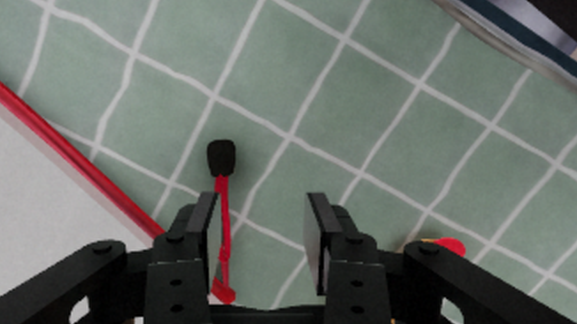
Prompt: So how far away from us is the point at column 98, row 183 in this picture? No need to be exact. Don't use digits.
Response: nineteen centimetres

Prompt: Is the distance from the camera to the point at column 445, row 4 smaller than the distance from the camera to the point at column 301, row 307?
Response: no

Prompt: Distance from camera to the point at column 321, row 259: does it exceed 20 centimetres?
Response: no

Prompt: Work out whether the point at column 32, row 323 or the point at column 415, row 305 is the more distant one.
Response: the point at column 415, row 305

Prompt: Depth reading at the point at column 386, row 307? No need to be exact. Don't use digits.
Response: eight centimetres

